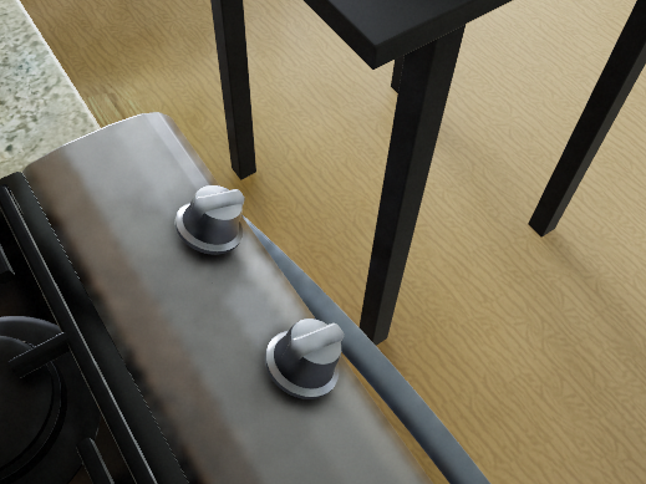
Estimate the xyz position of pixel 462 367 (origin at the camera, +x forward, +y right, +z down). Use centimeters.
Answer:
(145.2, 27.4, 24.6)

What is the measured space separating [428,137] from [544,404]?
729mm

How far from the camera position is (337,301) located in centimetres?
151.8

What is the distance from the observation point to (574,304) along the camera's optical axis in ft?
5.025

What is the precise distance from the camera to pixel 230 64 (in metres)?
1.354

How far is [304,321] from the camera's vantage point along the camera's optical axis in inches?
17.89

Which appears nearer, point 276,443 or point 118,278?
point 276,443

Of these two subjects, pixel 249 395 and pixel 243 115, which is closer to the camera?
pixel 249 395

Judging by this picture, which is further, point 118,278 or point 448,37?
point 448,37

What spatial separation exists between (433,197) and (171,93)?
705mm

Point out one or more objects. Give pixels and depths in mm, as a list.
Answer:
- stove knob [294,361]: 439 mm
- stove grate [39,356]: 432 mm

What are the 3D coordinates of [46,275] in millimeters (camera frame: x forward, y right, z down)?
(460, -176, 21)

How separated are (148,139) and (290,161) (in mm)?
1153

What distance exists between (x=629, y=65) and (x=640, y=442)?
0.700 metres

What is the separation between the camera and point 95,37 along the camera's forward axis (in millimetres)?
1899

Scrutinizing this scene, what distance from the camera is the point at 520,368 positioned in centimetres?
145.5

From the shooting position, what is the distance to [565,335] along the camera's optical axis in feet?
4.904

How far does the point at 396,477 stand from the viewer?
43.6 centimetres
